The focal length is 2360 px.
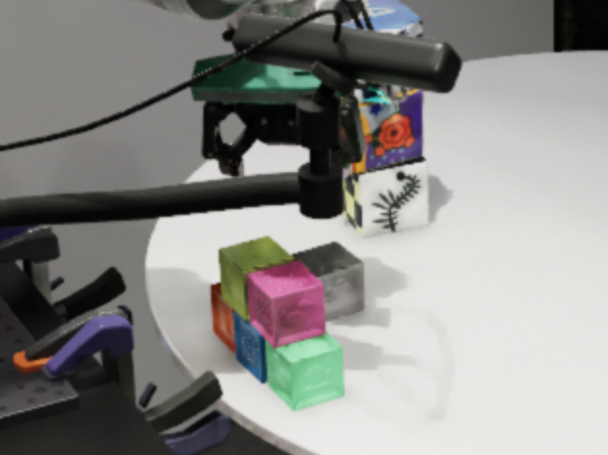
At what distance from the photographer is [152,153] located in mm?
3259

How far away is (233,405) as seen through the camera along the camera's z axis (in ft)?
7.128

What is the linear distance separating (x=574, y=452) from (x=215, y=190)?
55.7 centimetres

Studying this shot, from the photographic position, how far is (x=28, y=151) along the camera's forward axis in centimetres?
317.3

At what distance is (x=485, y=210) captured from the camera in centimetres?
250.1

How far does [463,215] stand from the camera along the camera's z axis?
2491 mm

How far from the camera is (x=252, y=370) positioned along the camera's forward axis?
2217mm

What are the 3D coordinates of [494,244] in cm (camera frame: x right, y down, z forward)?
(19.6, 1.8, 243.0)

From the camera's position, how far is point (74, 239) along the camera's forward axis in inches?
128.32

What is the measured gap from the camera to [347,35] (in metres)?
1.600

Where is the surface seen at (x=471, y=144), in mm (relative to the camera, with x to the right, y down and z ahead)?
(188, -93, 2645)
